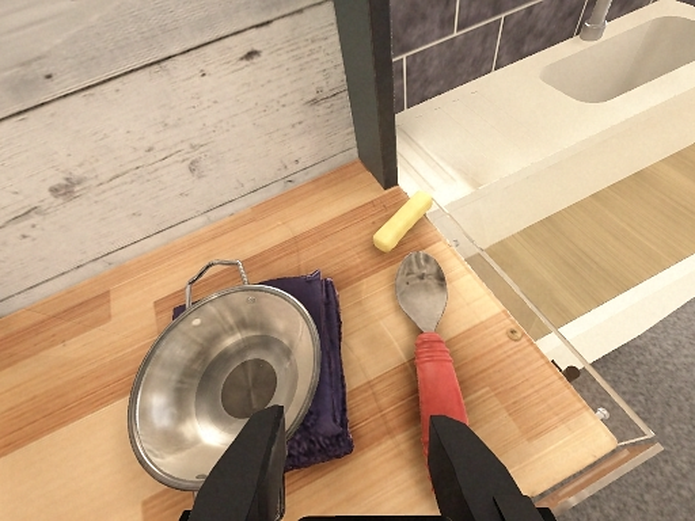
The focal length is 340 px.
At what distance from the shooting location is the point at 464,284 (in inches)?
8.50

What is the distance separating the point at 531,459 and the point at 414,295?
0.100 m

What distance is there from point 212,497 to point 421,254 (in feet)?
0.551

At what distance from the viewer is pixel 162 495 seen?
0.579ft

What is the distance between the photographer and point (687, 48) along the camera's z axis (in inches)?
13.61

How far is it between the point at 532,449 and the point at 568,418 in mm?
24

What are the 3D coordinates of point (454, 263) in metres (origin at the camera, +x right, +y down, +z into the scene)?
(0.070, 0.002, 0.225)

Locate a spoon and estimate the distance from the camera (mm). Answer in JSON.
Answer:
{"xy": [425, 285], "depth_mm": 217}

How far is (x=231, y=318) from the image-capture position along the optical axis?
8.02 inches

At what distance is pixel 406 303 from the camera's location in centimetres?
21.1

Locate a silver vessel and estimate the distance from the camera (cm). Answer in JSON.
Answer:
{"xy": [197, 403], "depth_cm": 18.9}

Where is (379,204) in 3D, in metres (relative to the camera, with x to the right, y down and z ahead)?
(0.025, -0.043, 0.265)

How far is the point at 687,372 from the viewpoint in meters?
0.690

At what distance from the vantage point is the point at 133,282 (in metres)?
0.259

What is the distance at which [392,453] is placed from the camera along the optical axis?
171 millimetres

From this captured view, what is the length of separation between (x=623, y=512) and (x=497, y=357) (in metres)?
0.678

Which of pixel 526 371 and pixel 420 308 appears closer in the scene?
pixel 526 371

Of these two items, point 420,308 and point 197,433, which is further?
point 420,308

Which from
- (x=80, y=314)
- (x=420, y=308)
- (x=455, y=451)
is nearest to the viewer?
(x=455, y=451)
